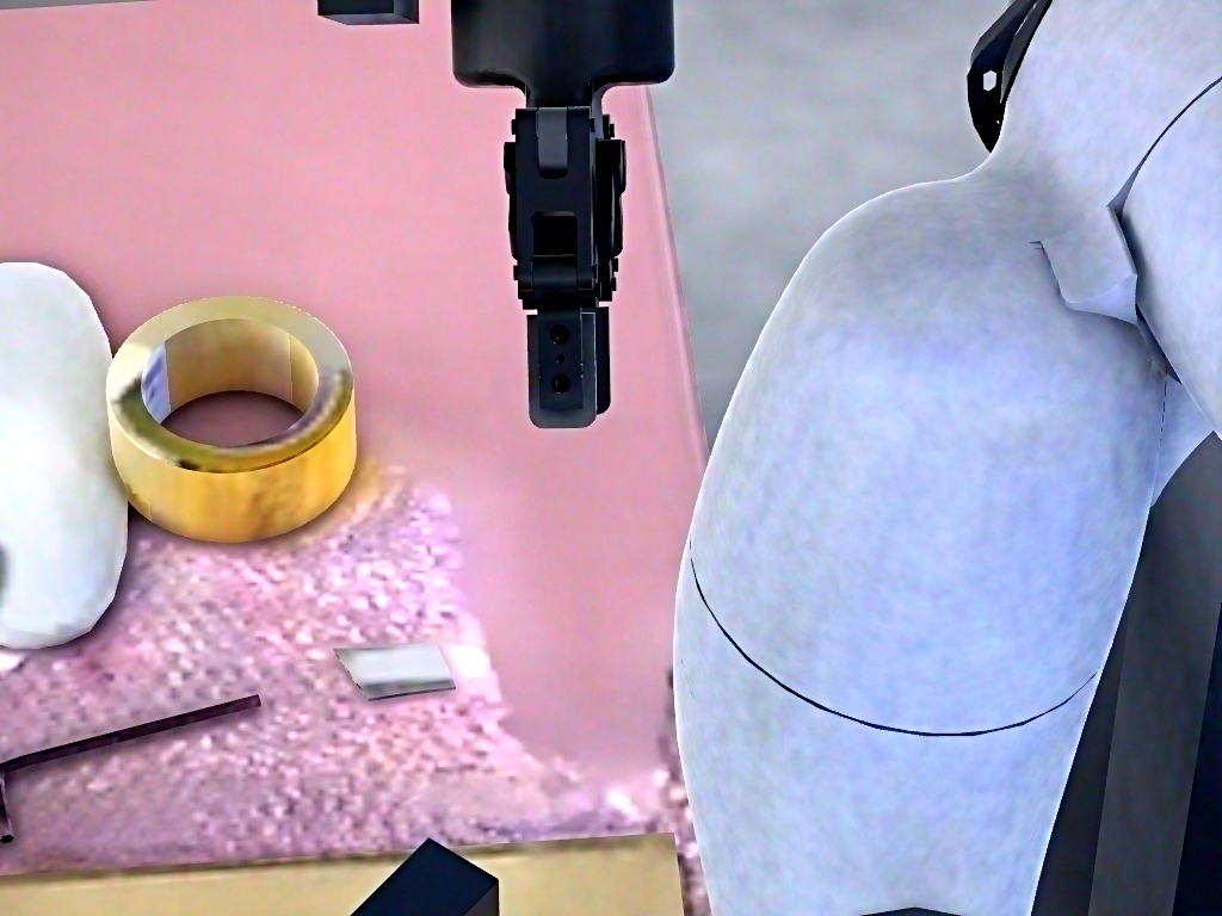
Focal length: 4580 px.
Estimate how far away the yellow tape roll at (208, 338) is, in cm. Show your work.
True size ≈ 10.5 cm
Opposite edges: (108, 424), (354, 413)
Apparent size = √((354 - 108)² + (424 - 413)²) = 246 px
Depth = focal length × true size / apparent size = 4580 × 10.5 / 246 = 195.5 cm
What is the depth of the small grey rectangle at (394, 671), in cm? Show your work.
True size ≈ 4.1 cm
Opposite edges: (349, 674), (448, 668)
Apparent size = √((448 - 349)² + (674 - 668)²) = 99 px
Depth = focal length × true size / apparent size = 4580 × 4.1 / 99 = 189.7 cm
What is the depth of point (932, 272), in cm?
106.8
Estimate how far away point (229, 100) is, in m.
2.16
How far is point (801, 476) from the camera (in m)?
1.08
